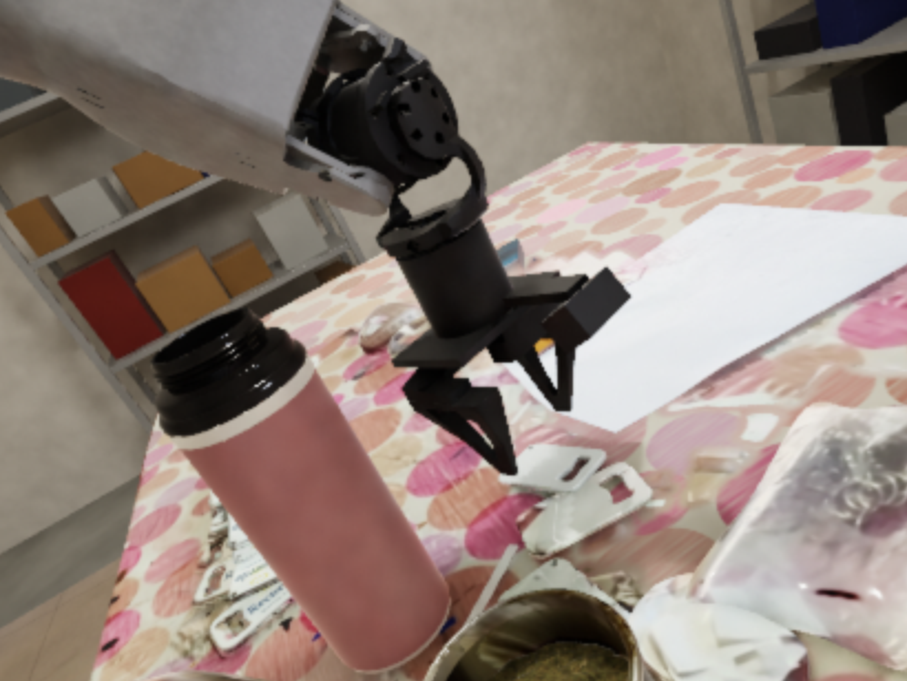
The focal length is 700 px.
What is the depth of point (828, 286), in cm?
55.2
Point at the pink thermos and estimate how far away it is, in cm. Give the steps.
Location: (343, 522)
Edge pixels: (188, 330), (431, 642)
Size in the image = √((431 - 188)² + (642 - 330)²) = 395 px
Real size ≈ 21.2 cm
Depth = focal length · real size / size in the image = 700 · 21.2 / 395 = 37.6 cm
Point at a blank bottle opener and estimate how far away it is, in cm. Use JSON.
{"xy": [545, 472], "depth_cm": 48.6}
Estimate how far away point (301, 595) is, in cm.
37.1
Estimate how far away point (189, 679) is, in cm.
18.9
